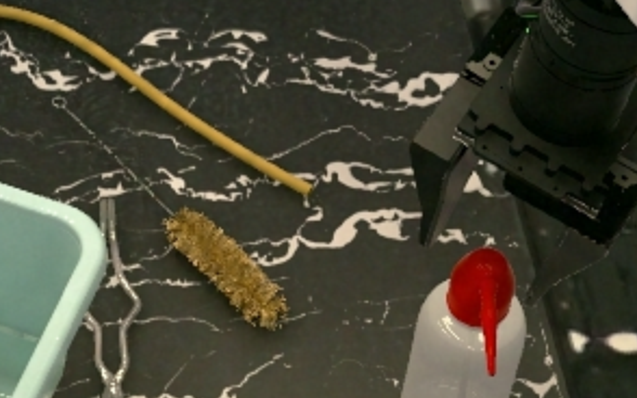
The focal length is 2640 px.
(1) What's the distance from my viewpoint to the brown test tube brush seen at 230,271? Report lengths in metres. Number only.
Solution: 1.52
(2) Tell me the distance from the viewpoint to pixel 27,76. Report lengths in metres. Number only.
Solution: 1.62
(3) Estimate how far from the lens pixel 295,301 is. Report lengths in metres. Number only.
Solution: 1.53
